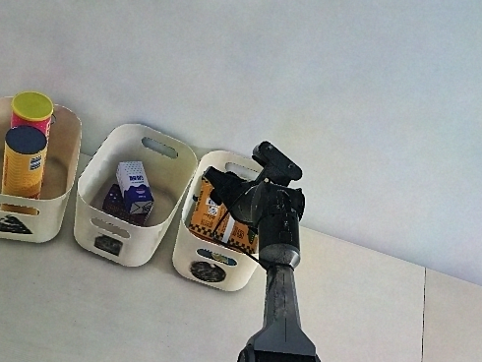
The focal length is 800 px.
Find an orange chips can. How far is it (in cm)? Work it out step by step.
Pixel: (23, 166)
Opposite edges: (4, 158), (44, 163)
Size in pixels = sqrt((44 - 4)^2 + (163 - 158)^2) = 40 px
True size: about 6.6 cm
Depth = focal length * true size / size in pixels = 800 * 6.6 / 40 = 132.0 cm
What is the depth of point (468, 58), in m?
1.371
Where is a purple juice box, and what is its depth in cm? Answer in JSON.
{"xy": [109, 205], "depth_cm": 156.9}
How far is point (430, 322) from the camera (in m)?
1.692
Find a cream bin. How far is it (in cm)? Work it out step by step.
Pixel: (131, 250)
Opposite edges: (99, 254), (157, 131)
Size in pixels = sqrt((157 - 99)^2 + (254 - 131)^2) = 136 px
True size: about 27.1 cm
Depth = focal length * true size / size in pixels = 800 * 27.1 / 136 = 159.4 cm
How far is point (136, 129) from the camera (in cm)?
157.1
